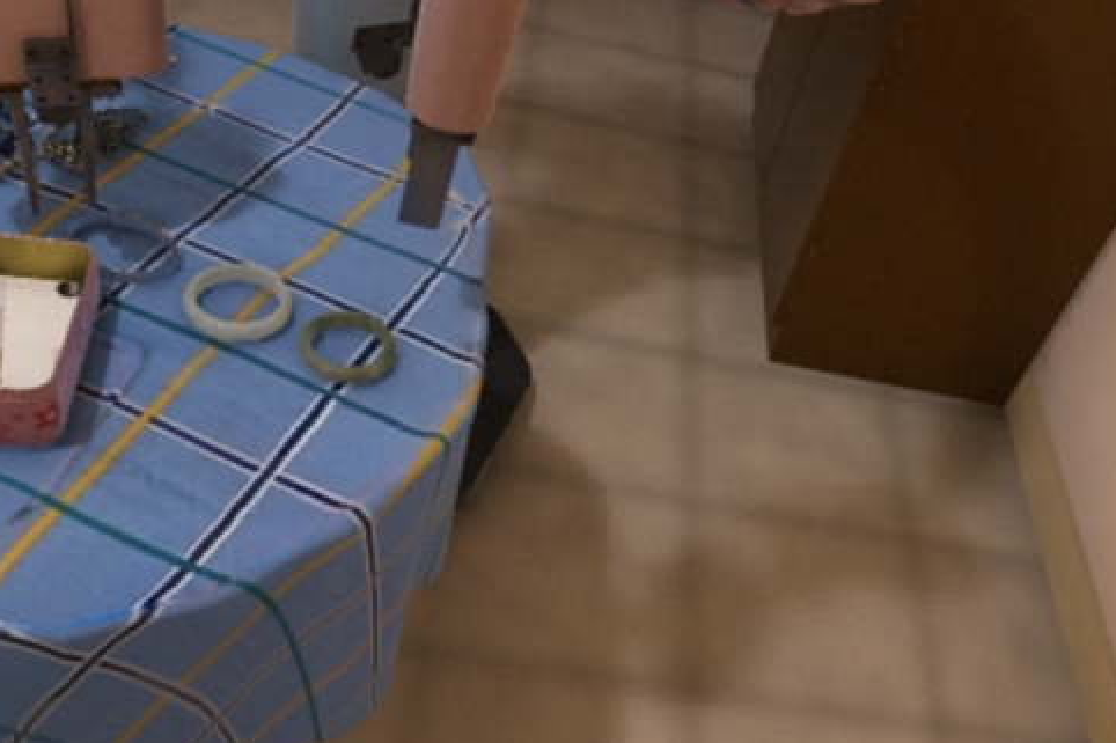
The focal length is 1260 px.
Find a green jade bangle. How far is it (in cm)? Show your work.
Position in the image: (385, 359)
Opposite edges: (299, 346), (395, 346)
Apparent size = 395 − 299 = 96 px
Physical size ≈ 6.5 cm
Depth = focal length × physical size ÷ apparent size = 1260 × 6.5 ÷ 96 = 85.3 cm
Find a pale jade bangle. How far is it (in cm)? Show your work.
Position in the image: (258, 276)
Opposite edges: (183, 302), (291, 302)
Apparent size = 291 − 183 = 108 px
Physical size ≈ 7.1 cm
Depth = focal length × physical size ÷ apparent size = 1260 × 7.1 ÷ 108 = 82.8 cm
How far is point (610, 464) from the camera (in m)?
1.694
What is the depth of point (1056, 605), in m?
1.706
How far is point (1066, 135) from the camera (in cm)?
163.7
